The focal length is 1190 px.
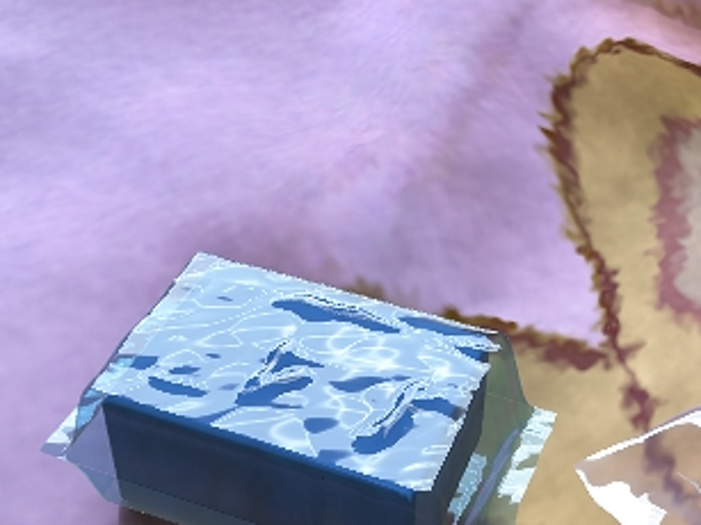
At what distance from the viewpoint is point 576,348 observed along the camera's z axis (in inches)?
7.07

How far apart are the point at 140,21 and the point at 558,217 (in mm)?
103

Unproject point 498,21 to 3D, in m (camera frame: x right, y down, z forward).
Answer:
(0.031, -0.051, 0.250)

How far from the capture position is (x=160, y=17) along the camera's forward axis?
0.25m

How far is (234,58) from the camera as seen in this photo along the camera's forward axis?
24.1cm

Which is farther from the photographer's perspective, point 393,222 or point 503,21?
point 503,21

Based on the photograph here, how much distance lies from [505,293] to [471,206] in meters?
0.02

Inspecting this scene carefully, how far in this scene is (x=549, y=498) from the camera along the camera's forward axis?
157 mm

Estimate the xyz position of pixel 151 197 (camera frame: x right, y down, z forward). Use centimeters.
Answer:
(-3.4, -1.1, 20.5)

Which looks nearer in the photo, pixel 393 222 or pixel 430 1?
pixel 393 222

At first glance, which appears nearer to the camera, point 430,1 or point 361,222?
point 361,222

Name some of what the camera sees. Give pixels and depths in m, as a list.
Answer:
- small blue box (432,450): 0.135 m

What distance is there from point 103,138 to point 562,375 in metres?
0.10

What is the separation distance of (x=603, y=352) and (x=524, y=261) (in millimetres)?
25

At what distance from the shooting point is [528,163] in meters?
0.21

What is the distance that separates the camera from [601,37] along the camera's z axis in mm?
244

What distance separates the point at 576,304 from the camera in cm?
18.7

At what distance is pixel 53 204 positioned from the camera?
0.669ft
